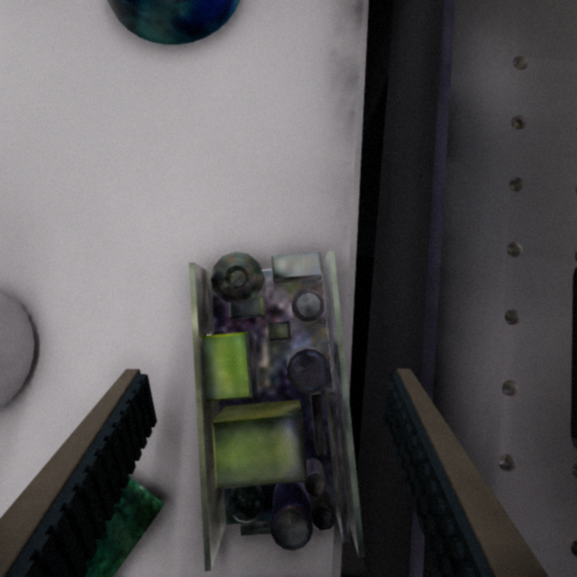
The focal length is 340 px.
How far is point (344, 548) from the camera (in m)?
0.556
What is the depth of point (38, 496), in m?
0.067
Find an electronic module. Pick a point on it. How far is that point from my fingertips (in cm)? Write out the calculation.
Where the fingertips would meet: at (270, 374), depth: about 11.9 cm
Electronic module: at (291, 462), depth: about 11.0 cm
Ahead = object depth - fingertip depth = 11.0 - 11.9 = -0.9 cm
Right of the fingertips: about 0.7 cm
Down from the fingertips: about 2.7 cm
Distance = sqrt(ahead^2 + right^2 + down^2) = sqrt((-0.9)^2 + 0.7^2 + 2.7^2) = 2.9 cm
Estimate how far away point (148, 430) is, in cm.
10.4
